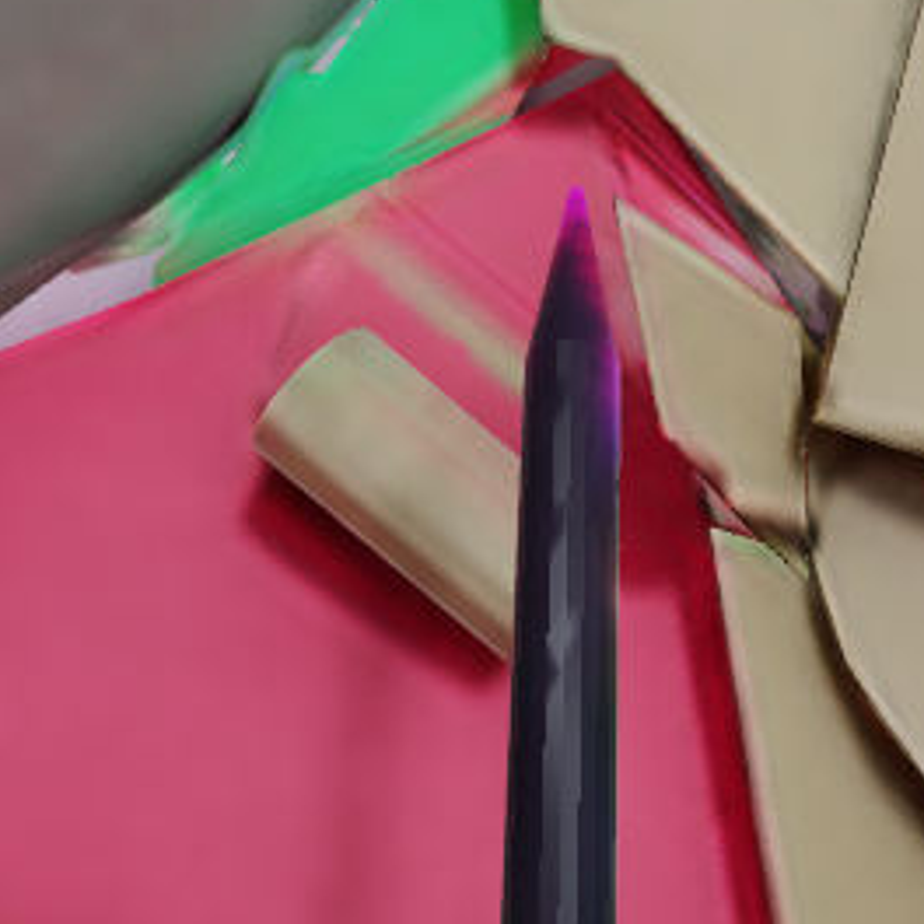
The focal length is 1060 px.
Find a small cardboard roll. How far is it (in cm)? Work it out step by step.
Location: (341, 407)
Edge pixels: (374, 549), (478, 426)
Apparent size = sqrt((478 - 374)^2 + (549 - 426)^2) = 161 px
Real size: about 3.2 cm
Distance from the camera = focal length * real size / apparent size = 1060 * 3.2 / 161 = 21.1 cm
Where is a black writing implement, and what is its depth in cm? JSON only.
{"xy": [579, 561], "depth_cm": 11.0}
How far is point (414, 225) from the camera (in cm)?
25.8
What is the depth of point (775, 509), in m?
0.252
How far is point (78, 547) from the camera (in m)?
0.209
